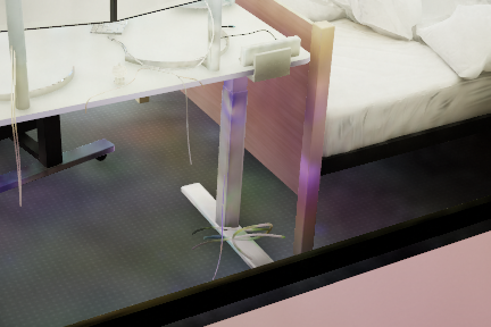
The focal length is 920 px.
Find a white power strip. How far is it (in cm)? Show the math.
Pixel: (265, 66)
Endpoints: (268, 41), (275, 78)
Span in the image = √((275 − 268)² + (78 − 41)²) = 38 px
Actual span ≈ 13.2 cm
Distance = focal length × actual span / span in the image = 920 × 13.2 / 38 = 319.6 cm
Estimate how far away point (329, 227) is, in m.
3.924
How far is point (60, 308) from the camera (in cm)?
340.1
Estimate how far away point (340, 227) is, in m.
3.927
